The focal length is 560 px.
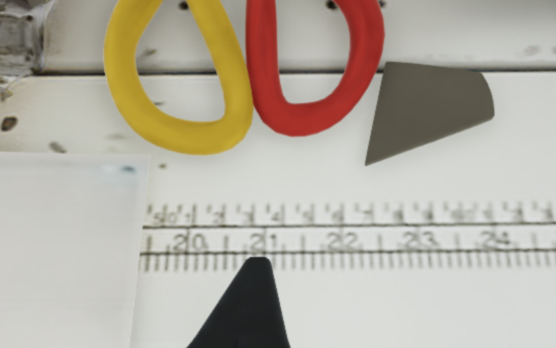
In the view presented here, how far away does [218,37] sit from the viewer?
20.3 centimetres

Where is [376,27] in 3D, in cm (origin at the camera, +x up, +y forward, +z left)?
(5.3, 20.1, -3.6)

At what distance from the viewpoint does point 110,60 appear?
203 millimetres

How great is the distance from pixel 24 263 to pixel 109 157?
0.04 meters

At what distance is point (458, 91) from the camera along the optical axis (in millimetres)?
198

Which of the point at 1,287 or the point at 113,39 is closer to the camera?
the point at 1,287

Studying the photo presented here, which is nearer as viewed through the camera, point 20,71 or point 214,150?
point 214,150

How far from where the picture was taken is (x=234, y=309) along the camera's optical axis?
9.7 cm

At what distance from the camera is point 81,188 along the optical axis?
19.5 cm

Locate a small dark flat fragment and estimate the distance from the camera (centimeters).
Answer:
(456, 99), 19.7 centimeters

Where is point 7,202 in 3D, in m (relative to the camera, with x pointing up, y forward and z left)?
(-0.010, 0.191, 0.089)

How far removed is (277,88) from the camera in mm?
196

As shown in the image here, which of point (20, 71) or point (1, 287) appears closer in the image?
point (1, 287)

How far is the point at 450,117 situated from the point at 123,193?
11.6 centimetres

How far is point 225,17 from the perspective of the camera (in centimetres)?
20.7

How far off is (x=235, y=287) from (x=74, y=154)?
0.12m

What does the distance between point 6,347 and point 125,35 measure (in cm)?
11.1

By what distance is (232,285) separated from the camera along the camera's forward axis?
106 millimetres
